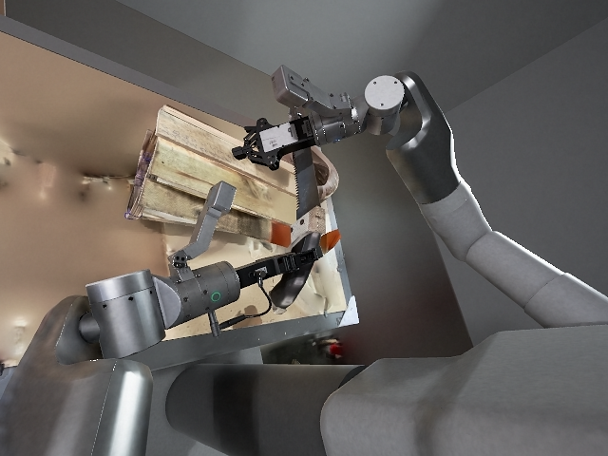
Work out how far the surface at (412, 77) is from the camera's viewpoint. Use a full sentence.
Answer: The estimated depth of the surface at (412, 77) from the camera is 42.4 cm.
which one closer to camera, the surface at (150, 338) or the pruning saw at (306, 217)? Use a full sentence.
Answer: Of the surface at (150, 338) and the pruning saw at (306, 217), the camera is closer to the surface at (150, 338).
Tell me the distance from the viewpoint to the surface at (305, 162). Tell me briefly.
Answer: The surface at (305, 162) is at a depth of 56.9 cm.
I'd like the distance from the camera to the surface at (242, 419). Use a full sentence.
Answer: Looking through the camera, the surface at (242, 419) is about 46.9 cm away.
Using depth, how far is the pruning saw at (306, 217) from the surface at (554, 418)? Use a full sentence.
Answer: From the pruning saw at (306, 217) to the surface at (554, 418) it is 36.7 cm.
